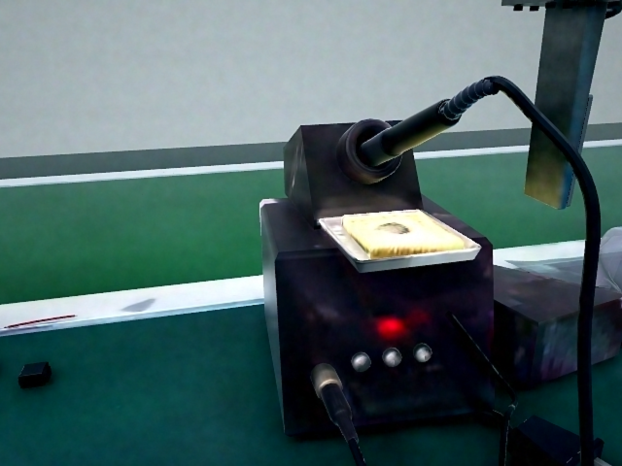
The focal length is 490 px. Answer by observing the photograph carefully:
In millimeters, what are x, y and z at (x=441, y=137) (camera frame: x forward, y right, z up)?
(1318, 348, 255)

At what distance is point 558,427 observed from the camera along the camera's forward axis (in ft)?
0.87

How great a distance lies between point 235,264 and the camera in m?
0.52

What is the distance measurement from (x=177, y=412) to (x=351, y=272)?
143 millimetres

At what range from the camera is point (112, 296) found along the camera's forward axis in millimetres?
443

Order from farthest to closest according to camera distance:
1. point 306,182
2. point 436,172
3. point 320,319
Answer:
1. point 436,172
2. point 306,182
3. point 320,319

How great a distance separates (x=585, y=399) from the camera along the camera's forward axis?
175mm

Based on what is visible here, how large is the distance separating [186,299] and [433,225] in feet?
0.82

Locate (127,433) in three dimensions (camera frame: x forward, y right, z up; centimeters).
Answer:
(28.8, -10.9, -11.9)

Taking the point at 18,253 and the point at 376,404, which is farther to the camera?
the point at 18,253

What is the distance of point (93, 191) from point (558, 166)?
765 millimetres

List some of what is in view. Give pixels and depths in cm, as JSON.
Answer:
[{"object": "black soldering iron", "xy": [396, 145], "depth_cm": 25.7}, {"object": "black cable", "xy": [502, 432], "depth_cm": 25.6}, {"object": "soldering iron cord", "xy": [583, 427], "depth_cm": 17.7}]

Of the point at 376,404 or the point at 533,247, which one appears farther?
the point at 533,247

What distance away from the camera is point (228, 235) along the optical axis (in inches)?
23.86

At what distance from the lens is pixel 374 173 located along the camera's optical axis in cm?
29.5

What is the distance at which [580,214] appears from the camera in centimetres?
66.9

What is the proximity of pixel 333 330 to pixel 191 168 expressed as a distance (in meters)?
0.76

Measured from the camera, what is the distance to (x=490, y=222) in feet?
2.10
